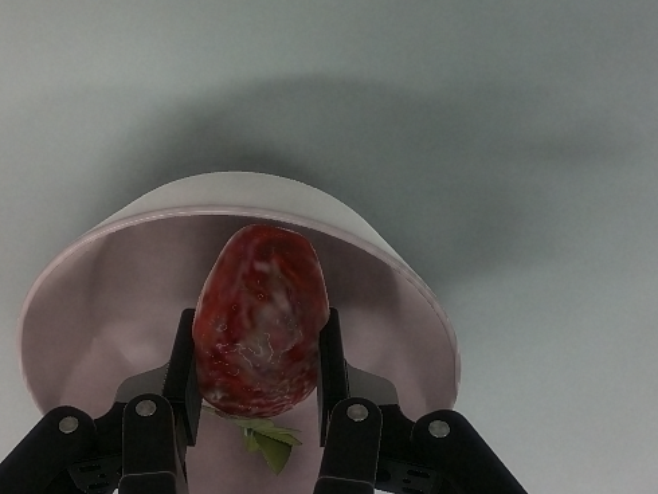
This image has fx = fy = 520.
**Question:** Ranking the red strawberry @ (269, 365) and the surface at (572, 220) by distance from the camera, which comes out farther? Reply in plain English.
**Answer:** Between the red strawberry @ (269, 365) and the surface at (572, 220), the object deeper in the scene is the surface at (572, 220).

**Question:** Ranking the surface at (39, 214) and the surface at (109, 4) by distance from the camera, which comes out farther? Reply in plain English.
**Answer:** Between the surface at (39, 214) and the surface at (109, 4), the object deeper in the scene is the surface at (39, 214).

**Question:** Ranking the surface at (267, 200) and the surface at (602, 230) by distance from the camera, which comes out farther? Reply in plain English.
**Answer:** Between the surface at (267, 200) and the surface at (602, 230), the object deeper in the scene is the surface at (602, 230).

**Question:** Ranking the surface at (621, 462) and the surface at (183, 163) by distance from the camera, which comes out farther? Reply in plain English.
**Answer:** Between the surface at (621, 462) and the surface at (183, 163), the object deeper in the scene is the surface at (621, 462).

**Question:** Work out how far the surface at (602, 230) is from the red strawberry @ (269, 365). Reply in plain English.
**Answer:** Going straight from the surface at (602, 230) to the red strawberry @ (269, 365) covers 121 mm.

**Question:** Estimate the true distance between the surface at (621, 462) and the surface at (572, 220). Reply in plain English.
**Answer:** Straight-line distance, the surface at (621, 462) to the surface at (572, 220): 191 mm.

